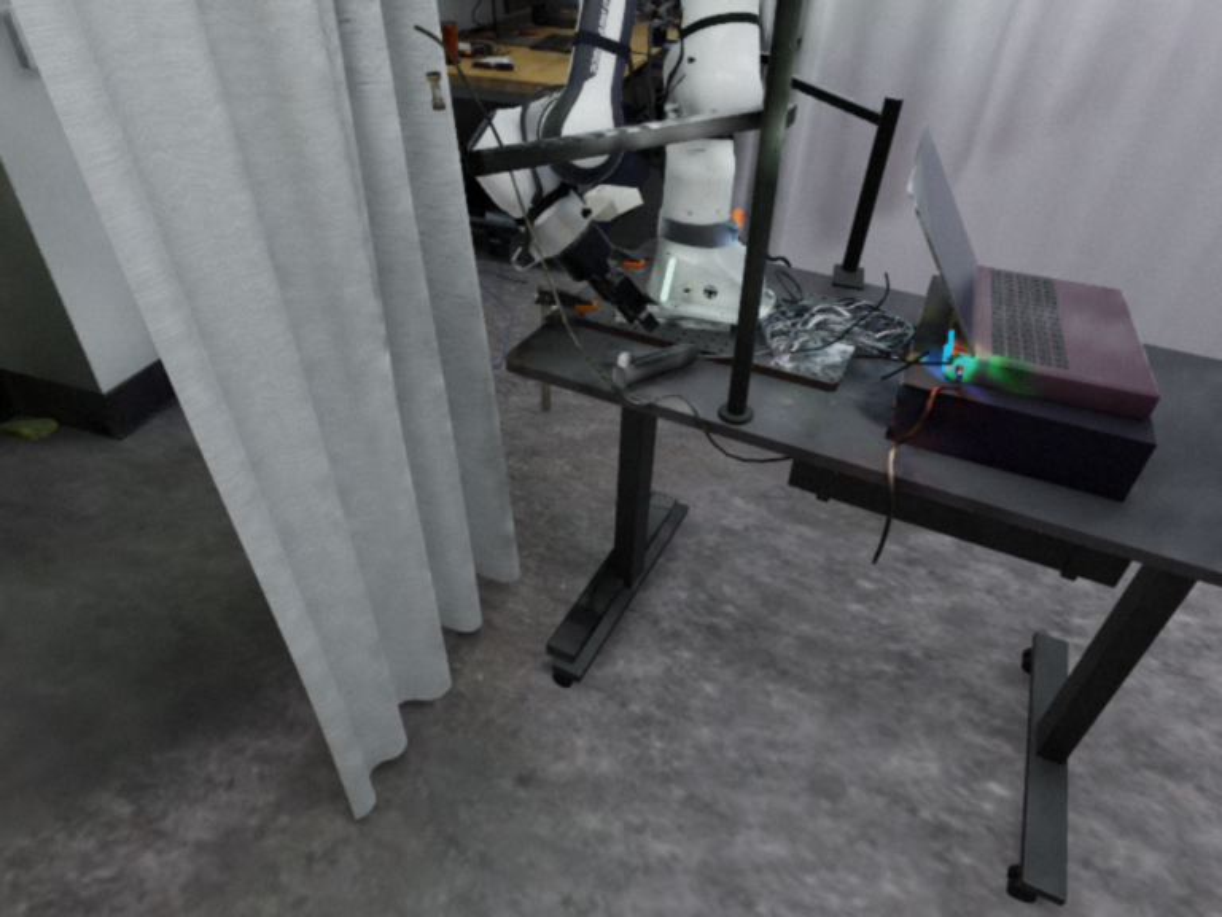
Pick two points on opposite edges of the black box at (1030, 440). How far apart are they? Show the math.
Physical size ≈ 10.3 cm
Opposite edges: (1021, 475), (1041, 399)
Apparent size = √((1041 - 1021)² + (475 - 399)²) = 79 px
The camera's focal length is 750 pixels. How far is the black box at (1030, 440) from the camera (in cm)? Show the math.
Distance from the camera = focal length × physical size / apparent size = 750 × 10.3 / 79 = 97.8 cm
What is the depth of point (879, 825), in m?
1.441
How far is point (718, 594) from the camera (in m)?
1.891
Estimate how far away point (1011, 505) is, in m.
0.951
